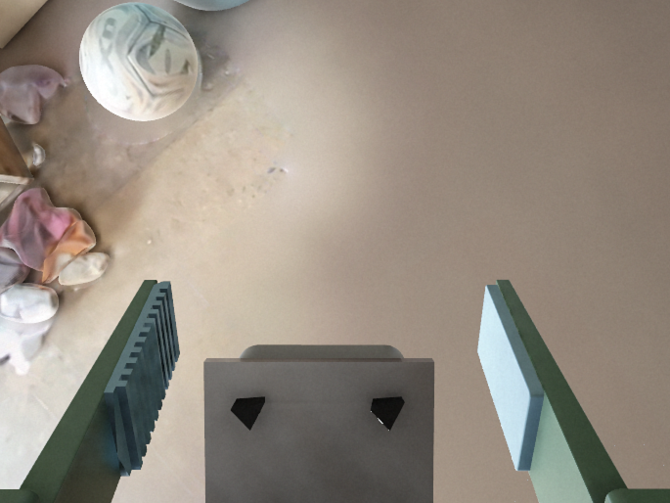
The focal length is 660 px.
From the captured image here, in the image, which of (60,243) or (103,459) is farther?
(60,243)

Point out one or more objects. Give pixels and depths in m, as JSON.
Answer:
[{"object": "football", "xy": [126, 63], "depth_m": 1.056}, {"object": "pale mauve rag", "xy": [8, 91], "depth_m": 1.331}, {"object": "white rag", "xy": [16, 306], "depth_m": 1.330}, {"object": "cream cloth", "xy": [84, 272], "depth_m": 1.279}, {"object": "orange rag", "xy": [69, 251], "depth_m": 1.304}]

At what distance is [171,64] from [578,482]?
107.3cm

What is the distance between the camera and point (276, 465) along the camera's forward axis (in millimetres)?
78

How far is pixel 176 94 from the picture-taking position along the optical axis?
44.11 inches

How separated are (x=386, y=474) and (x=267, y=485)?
1.4 cm

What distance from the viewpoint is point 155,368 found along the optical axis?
6.41 inches

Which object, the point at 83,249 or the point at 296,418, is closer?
the point at 296,418

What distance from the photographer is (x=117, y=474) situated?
146 millimetres

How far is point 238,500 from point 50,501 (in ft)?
0.17

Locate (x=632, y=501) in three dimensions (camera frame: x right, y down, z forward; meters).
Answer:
(0.047, 0.039, 0.104)

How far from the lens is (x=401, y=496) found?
7.8cm

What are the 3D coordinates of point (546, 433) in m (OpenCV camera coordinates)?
(0.044, 0.038, 0.138)

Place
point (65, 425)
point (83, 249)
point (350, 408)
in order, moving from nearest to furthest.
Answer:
1. point (350, 408)
2. point (65, 425)
3. point (83, 249)

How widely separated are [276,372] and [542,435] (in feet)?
0.28

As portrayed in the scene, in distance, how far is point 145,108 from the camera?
1.11 meters

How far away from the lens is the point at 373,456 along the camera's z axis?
0.08 m

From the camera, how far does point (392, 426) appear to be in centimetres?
7.8
